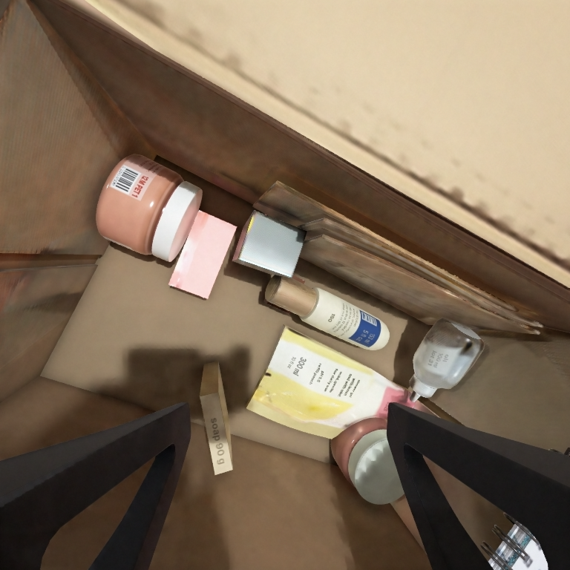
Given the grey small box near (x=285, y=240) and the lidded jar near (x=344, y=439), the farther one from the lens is the lidded jar.
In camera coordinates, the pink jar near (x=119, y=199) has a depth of 0.250 metres.
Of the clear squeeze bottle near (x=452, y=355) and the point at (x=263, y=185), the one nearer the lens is the point at (x=263, y=185).
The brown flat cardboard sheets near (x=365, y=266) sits 0.273 metres from the camera.
